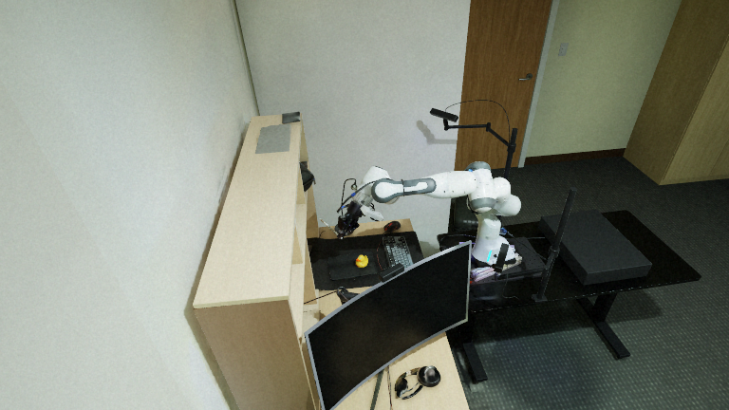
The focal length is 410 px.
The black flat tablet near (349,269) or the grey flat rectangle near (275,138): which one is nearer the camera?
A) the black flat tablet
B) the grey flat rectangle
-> B) the grey flat rectangle
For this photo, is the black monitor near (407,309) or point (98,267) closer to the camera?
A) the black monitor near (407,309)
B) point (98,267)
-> B) point (98,267)
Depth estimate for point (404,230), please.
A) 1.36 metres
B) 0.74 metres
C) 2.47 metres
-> C) 2.47 metres
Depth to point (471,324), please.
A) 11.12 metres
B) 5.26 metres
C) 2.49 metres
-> C) 2.49 metres
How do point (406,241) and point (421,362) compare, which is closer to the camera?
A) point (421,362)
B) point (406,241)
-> A) point (421,362)
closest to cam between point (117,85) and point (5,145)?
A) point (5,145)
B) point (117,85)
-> A) point (5,145)
